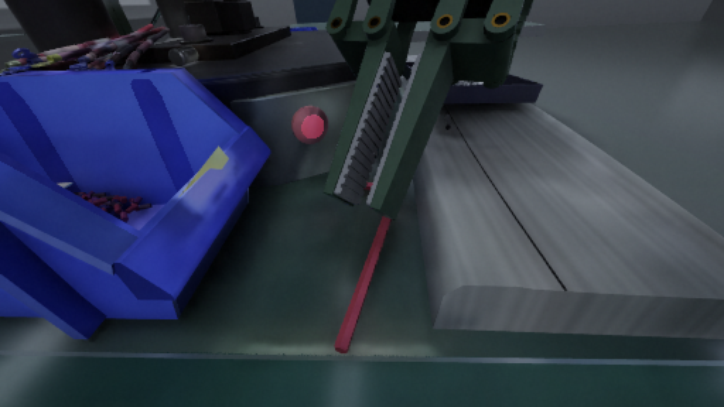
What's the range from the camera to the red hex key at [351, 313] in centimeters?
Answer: 11.9
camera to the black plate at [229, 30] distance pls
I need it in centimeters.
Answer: 28.8
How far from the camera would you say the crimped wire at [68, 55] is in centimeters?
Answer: 17.4
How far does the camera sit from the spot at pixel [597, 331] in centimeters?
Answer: 11.2
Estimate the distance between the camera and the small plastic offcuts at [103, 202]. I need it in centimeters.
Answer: 18.3
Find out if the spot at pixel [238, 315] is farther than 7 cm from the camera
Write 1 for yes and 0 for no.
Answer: 1
